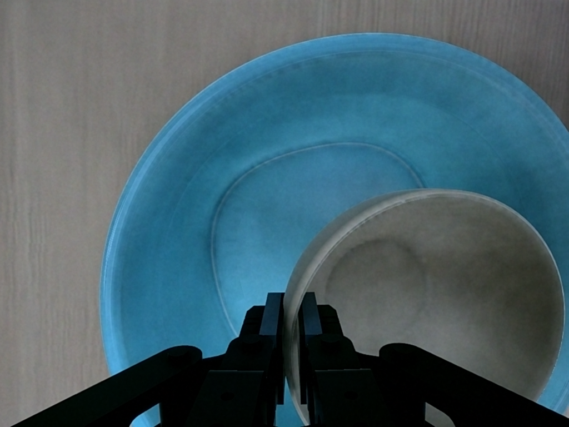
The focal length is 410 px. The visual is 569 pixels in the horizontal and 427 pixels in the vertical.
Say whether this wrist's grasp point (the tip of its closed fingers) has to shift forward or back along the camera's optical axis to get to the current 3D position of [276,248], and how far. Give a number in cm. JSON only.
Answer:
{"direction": "forward", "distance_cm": 9.7}

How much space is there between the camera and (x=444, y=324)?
0.180 meters

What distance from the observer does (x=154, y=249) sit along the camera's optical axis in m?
0.174

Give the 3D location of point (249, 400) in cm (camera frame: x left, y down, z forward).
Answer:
(0.7, 3.6, 7.8)

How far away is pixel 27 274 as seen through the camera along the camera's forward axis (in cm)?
23.1

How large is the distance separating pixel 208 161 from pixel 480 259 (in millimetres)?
122

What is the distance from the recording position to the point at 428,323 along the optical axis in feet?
0.598

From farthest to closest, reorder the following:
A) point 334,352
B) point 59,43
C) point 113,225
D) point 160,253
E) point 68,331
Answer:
point 68,331 > point 59,43 > point 160,253 > point 113,225 > point 334,352

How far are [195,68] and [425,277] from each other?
0.535 ft

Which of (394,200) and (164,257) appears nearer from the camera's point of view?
(394,200)

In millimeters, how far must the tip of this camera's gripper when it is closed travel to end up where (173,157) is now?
78

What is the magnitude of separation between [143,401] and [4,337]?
0.643 ft

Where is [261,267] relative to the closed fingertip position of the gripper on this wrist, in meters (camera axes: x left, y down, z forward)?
(0.016, -0.008, 0.097)

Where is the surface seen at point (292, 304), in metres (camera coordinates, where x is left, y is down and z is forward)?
(-0.002, 0.028, 0.124)

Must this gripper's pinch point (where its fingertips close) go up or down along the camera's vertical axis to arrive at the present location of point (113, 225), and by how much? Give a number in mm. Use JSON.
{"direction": "up", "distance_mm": 36}

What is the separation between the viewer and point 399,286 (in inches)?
7.13

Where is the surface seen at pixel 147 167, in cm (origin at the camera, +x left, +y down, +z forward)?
(5.1, -1.7, 15.2)

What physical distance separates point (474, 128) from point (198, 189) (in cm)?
13.3

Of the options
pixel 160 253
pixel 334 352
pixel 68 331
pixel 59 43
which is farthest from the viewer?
pixel 68 331

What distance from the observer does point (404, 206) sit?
6.22 inches

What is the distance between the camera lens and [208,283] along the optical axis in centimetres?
23.4

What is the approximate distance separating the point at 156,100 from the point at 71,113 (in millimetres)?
46

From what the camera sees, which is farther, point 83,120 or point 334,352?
point 83,120

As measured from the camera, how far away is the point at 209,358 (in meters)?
0.112

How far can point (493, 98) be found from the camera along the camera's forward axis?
17.3cm

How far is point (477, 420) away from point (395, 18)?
0.222 metres

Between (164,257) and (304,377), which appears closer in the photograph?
(304,377)
